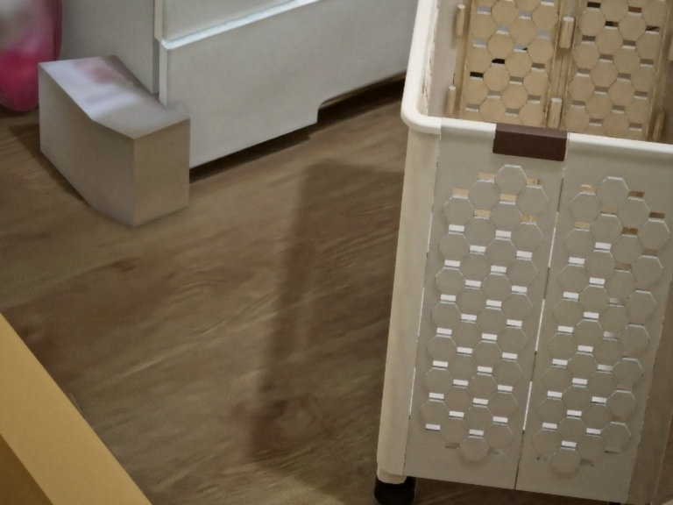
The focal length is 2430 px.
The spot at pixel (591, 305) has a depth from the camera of 221 cm.
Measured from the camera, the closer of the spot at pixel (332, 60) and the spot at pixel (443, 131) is the spot at pixel (443, 131).
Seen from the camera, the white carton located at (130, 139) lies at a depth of 267 cm.
